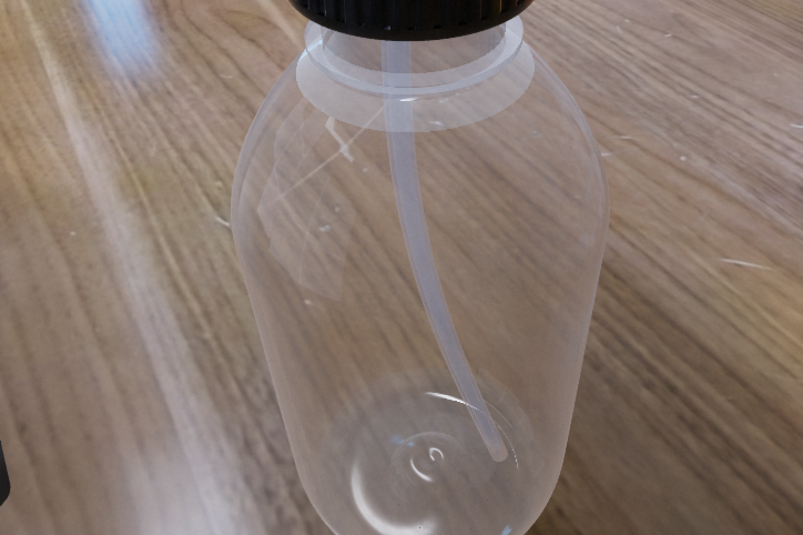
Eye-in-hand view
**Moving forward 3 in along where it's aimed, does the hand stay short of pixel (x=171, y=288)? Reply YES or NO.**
YES.

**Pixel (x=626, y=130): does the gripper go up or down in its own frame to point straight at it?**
Down.

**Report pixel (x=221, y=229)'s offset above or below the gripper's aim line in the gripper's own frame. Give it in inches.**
1.9 in down.

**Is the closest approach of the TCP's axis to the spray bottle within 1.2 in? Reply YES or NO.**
YES.

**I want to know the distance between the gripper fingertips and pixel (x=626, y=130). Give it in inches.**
9.6 in.

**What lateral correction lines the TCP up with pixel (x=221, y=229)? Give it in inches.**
2.8 in left.

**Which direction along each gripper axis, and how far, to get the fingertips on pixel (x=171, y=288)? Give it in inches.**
3.2 in left, 2.3 in down and 6.1 in forward.

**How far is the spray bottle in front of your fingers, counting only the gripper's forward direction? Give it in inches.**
1.3 in.

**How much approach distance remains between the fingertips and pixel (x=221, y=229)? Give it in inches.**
7.1 in.

